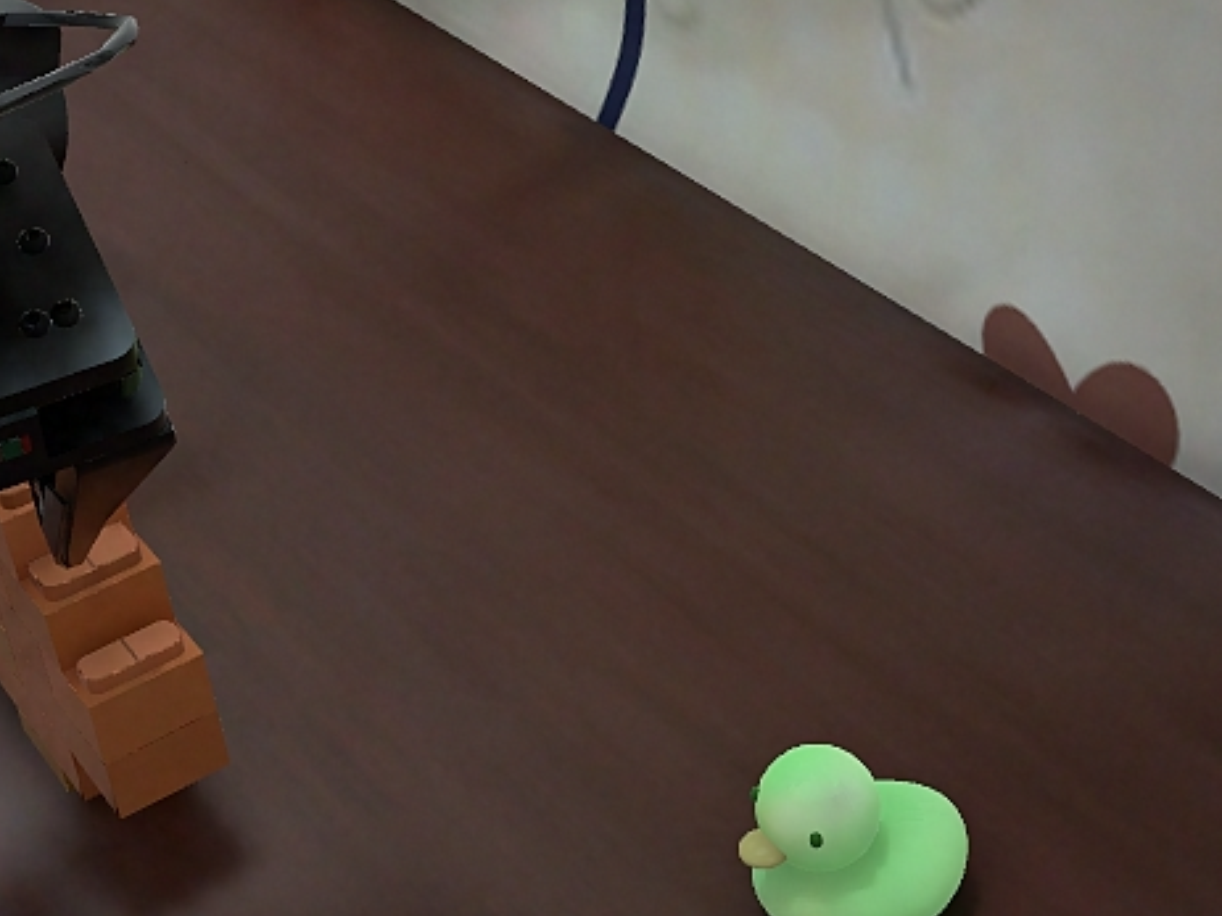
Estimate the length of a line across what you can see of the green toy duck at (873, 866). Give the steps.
Actual size: about 5.0 cm
Edges: (755, 814), (949, 900)
Size in pixels = sqrt((949 - 755)^2 + (900 - 814)^2) = 212 px
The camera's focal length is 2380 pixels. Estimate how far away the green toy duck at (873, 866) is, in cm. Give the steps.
Distance = focal length * actual size / size in pixels = 2380 * 5.0 / 212 = 56.1 cm
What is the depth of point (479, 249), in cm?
83.2
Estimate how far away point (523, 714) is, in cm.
64.1
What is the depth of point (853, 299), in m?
0.77
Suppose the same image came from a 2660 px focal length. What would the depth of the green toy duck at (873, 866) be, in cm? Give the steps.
Distance = focal length * actual size / size in pixels = 2660 * 5.0 / 212 = 62.7 cm
